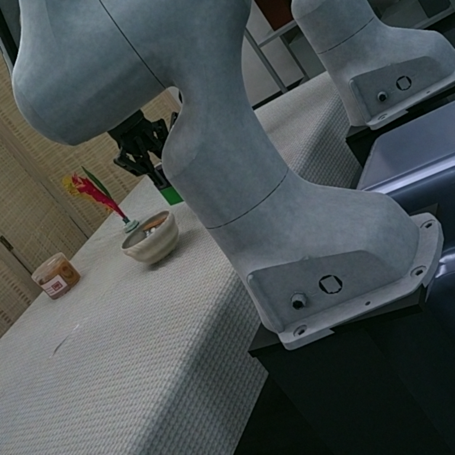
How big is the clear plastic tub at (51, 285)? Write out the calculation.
Physical size ~ 7.9 cm
Edges: (45, 292), (74, 267)
Apparent size = sqrt((74 - 45)**2 + (292 - 267)**2) = 38 px
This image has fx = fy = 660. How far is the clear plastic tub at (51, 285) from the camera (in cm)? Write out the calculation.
Depth = focal length * physical size / apparent size = 660 * 7.9 / 38 = 137.2 cm
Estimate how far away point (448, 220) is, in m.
0.806
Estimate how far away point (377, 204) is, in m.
0.661
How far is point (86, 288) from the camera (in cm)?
134.1
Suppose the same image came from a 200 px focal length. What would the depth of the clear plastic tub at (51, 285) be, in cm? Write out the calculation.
Depth = focal length * physical size / apparent size = 200 * 7.9 / 38 = 41.6 cm
